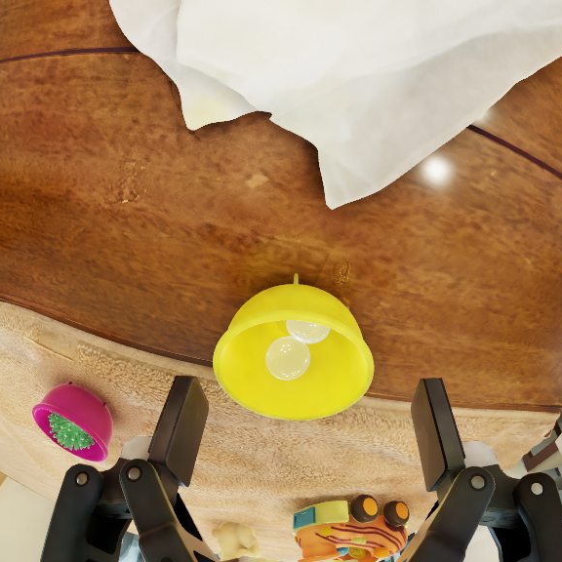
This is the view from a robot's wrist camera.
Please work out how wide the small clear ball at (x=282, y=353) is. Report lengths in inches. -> It measures about 0.8 inches.
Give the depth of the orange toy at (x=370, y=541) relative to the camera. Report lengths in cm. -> That's 22.6 centimeters.
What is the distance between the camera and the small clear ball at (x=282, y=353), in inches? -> I'd estimate 5.5 inches.
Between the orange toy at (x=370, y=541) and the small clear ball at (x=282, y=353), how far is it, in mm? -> That's roughly 231 millimeters.
